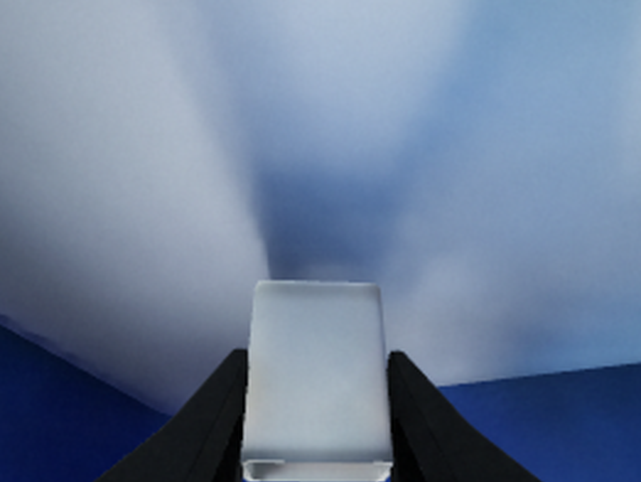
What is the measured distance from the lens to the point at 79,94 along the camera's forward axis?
9.4 centimetres

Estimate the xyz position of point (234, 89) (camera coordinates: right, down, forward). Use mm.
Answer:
(-16, -27, 93)

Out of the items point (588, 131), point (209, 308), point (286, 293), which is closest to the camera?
point (588, 131)

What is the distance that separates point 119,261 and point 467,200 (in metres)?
0.095

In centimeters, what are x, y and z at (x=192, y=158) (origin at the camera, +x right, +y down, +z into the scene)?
(-2.7, -1.7, 10.6)

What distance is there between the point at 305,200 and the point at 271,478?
0.225 ft

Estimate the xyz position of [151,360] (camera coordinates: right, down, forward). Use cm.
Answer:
(-6.8, 4.9, 18.7)

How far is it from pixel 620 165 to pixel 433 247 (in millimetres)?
45

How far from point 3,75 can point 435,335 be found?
0.142 metres

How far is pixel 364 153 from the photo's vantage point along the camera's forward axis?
10.5cm

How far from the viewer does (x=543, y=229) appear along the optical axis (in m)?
0.124

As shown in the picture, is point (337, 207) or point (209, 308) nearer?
point (337, 207)

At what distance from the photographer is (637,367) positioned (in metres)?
0.188

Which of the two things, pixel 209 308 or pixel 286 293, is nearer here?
pixel 286 293

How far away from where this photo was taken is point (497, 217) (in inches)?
4.74

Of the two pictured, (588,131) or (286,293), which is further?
(286,293)

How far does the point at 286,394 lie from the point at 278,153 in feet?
0.173

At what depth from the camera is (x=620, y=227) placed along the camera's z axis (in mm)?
123

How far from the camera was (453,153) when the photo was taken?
105 millimetres

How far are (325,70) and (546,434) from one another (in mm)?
170

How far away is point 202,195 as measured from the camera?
0.376ft

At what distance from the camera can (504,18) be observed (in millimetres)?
83

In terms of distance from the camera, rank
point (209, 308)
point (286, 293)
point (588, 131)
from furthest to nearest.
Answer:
point (209, 308) → point (286, 293) → point (588, 131)
